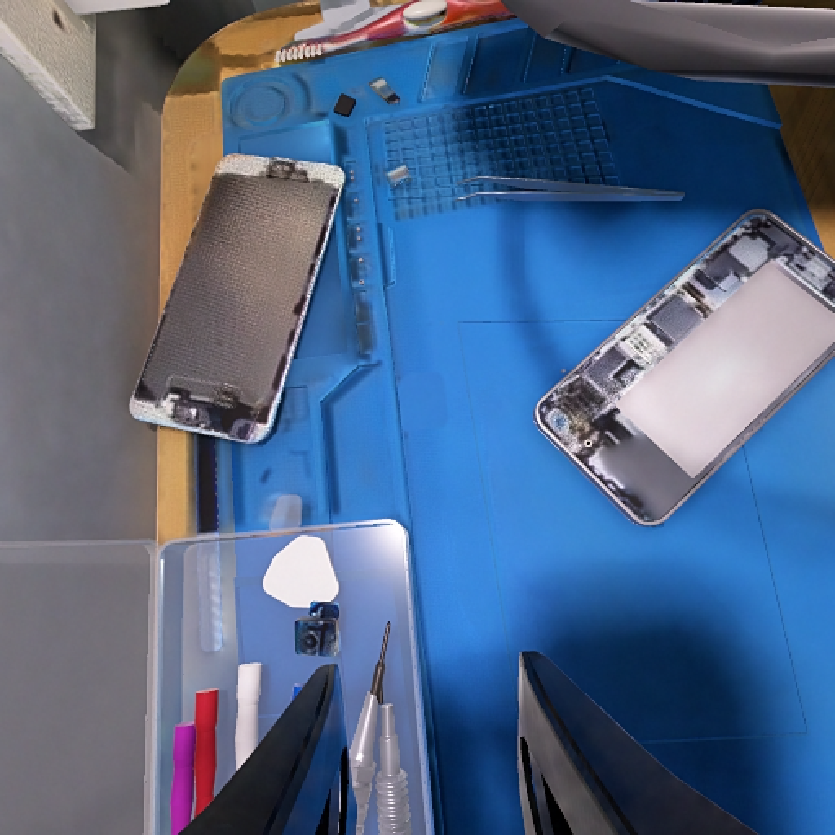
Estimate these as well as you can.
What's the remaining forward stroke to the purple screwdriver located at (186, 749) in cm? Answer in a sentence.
The approach-axis offset between the TCP and the purple screwdriver located at (186, 749) is 8.7 centimetres.
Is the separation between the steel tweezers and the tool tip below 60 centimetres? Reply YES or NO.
YES
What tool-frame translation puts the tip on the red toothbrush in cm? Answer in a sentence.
Seen from the gripper's frame, the fingertips reach the red toothbrush by moving 2.2 centimetres to the right, 19.5 centimetres up and 26.5 centimetres forward.
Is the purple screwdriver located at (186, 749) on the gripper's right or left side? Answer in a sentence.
From the hand's current position, the purple screwdriver located at (186, 749) is to the left.
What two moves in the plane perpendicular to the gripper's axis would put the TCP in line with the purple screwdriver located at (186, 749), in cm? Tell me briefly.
You'd move 8.8 centimetres to the left and 11.3 centimetres down.
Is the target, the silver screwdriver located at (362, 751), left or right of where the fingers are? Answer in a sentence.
Relative to the gripper, the silver screwdriver located at (362, 751) is on the left.
